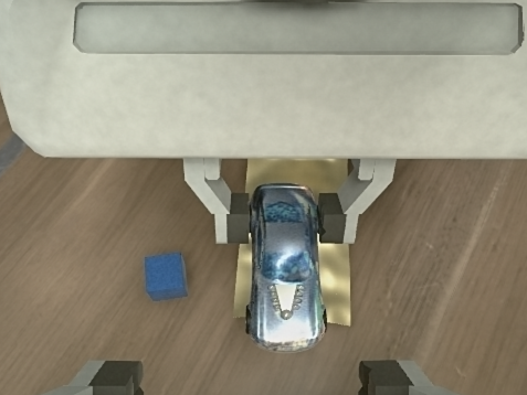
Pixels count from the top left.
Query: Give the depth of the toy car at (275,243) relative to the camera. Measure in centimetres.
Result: Approx. 19.5 cm
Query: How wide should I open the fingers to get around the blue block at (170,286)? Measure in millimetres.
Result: Approx. 26 mm
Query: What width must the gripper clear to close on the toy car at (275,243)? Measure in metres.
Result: Approx. 0.029 m
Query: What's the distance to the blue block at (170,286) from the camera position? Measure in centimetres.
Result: Approx. 30.6 cm
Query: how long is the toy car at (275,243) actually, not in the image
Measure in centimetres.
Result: Approx. 7.5 cm
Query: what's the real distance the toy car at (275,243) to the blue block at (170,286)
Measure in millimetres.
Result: Approx. 134 mm
